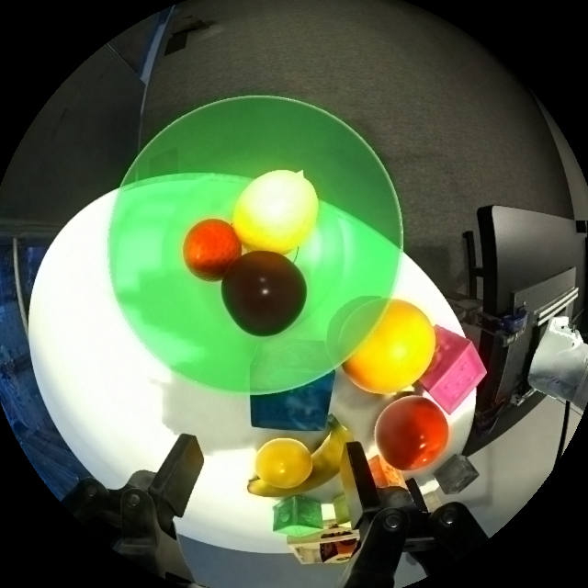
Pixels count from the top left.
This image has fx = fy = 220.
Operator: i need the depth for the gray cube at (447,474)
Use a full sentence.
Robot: In this image, the depth of the gray cube at (447,474) is roughly 199 millimetres.
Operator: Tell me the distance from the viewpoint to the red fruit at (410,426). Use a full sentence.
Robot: The picture puts the red fruit at (410,426) at a depth of 141 millimetres.
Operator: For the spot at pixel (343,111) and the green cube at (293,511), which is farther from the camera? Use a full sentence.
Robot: Between the spot at pixel (343,111) and the green cube at (293,511), the greater distance from the camera belongs to the spot at pixel (343,111).
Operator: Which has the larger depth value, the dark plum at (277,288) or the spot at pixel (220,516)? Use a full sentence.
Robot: Between the dark plum at (277,288) and the spot at pixel (220,516), the greater distance from the camera belongs to the spot at pixel (220,516).
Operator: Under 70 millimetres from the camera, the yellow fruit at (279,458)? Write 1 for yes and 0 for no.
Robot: 0
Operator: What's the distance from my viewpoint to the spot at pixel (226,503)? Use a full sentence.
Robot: The estimated depth of the spot at pixel (226,503) from the camera is 230 millimetres.
